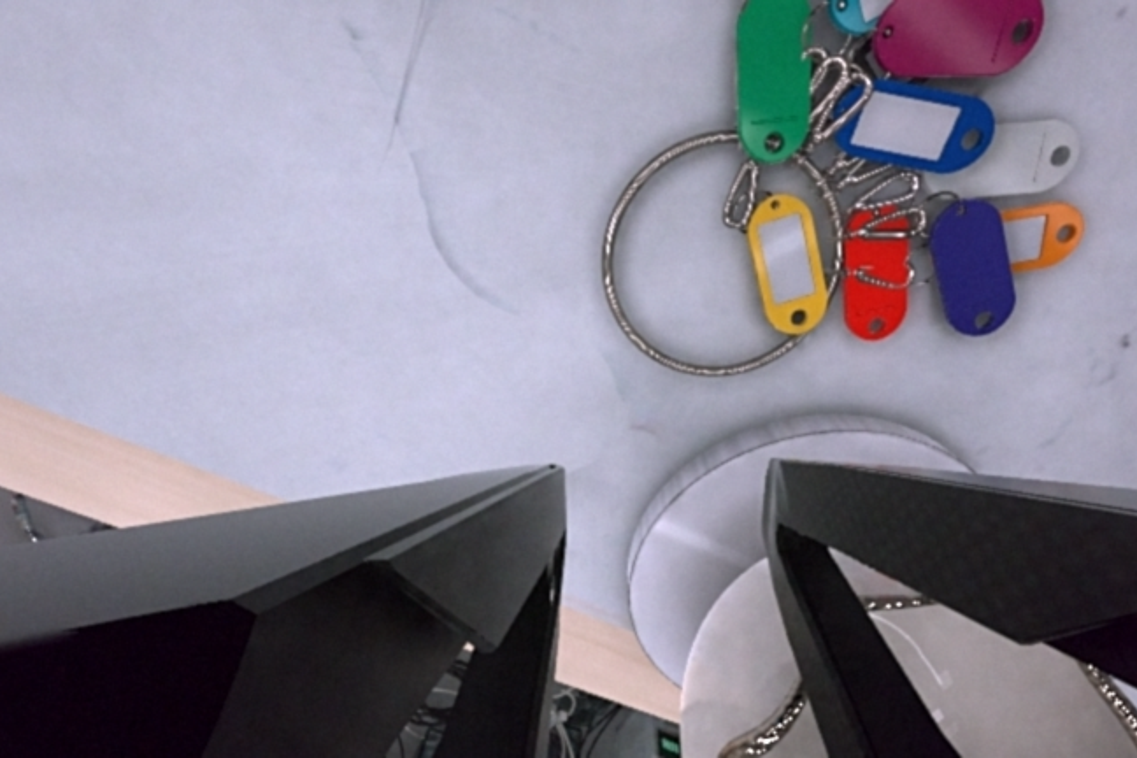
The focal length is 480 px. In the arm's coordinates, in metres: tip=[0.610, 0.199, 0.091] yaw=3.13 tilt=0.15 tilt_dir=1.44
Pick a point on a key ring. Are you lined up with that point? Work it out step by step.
Key ring: at (930, 130)
Where the gripper would land: (637, 321)
Gap right in the image ~ 0.090 m
Gap up in the image ~ 0.064 m
Image right, in the arm's axes = (cos(yaw), sin(yaw)) = (cos(3.13), sin(3.13)) = (-1.000, 0.012)
Image up, in the arm's axes = (-sin(yaw), cos(yaw)) = (-0.012, -1.000)
Move = gap right * image right + gap up * image up = 0.090 * (-1.000, 0.012) + 0.064 * (-0.012, -1.000) = (-0.091, -0.063) m
New position = tip + move = (0.610, 0.199) + (-0.091, -0.063) = (0.519, 0.136) m
Distance to move = sqrt((-0.091)**2 + (-0.063)**2) = 0.111 m
Lined up (within 0.02 m)? 0.111 >= 0.02, so no
